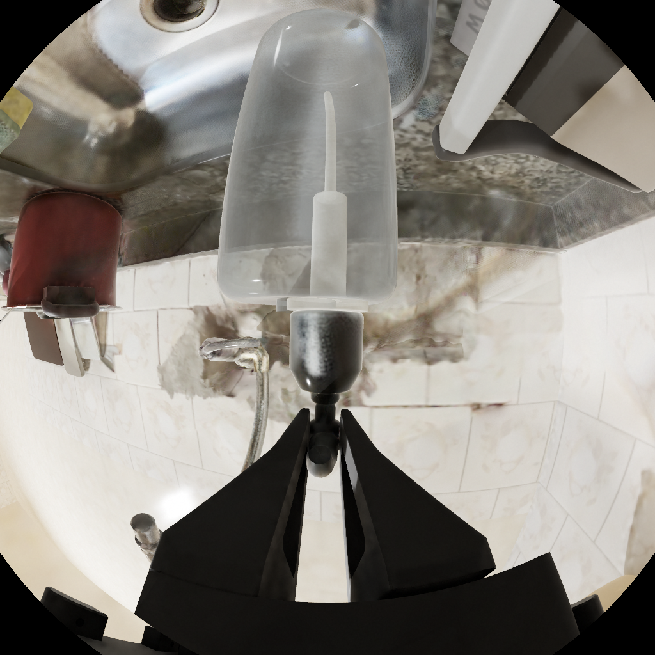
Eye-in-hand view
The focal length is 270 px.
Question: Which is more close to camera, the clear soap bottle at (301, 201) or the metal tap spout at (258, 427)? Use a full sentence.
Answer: In the comparison between the clear soap bottle at (301, 201) and the metal tap spout at (258, 427), the closer to the camera is the clear soap bottle.

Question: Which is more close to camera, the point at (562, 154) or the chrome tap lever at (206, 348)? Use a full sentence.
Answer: In the comparison between the point at (562, 154) and the chrome tap lever at (206, 348), the closer to the camera is the point at (562, 154).

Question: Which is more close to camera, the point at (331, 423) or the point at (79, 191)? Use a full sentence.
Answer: In the comparison between the point at (331, 423) and the point at (79, 191), the closer to the camera is the point at (331, 423).

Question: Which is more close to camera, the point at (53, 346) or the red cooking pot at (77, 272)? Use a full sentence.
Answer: In the comparison between the point at (53, 346) and the red cooking pot at (77, 272), the closer to the camera is the red cooking pot at (77, 272).

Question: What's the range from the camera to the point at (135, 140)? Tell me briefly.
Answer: The point at (135, 140) sits 26.6 centimetres from the camera.

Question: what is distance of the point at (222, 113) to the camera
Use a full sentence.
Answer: The distance from the camera to the point at (222, 113) is 24.8 centimetres.

